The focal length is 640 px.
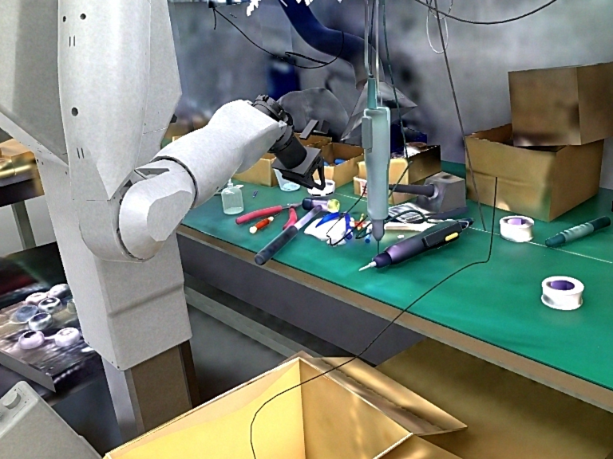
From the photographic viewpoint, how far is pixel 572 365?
823 millimetres

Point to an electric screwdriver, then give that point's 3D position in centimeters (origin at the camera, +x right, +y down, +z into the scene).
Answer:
[417,247], at (19.5, 3.2, 113.7)

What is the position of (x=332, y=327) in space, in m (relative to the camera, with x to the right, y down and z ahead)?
(0.096, 0.361, 2.375)

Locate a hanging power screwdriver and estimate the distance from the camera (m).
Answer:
[378, 195], 1.052 m

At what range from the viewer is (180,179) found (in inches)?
36.46

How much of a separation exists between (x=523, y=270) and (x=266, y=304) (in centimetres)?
168.8

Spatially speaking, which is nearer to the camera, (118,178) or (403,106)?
(118,178)

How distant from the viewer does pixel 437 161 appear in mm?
1451

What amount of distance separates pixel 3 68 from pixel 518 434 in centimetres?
98.7

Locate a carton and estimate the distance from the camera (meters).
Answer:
[571, 110], 1.214 meters

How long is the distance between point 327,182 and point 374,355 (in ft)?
3.02

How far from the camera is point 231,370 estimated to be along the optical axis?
7.553 feet

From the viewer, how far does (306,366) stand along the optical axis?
118.0cm

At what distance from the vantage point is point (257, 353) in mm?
2393

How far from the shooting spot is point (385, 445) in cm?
105.3

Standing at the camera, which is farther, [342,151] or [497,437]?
[342,151]

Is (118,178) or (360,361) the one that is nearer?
(118,178)

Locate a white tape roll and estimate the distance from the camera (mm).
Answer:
(554,288), 984 mm

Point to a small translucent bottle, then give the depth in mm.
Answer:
[231,202], 1433 mm

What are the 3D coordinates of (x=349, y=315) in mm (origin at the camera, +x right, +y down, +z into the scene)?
(151, 304, 2279)

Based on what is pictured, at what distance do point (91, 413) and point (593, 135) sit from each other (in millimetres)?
1405

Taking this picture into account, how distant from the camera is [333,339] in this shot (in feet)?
7.86
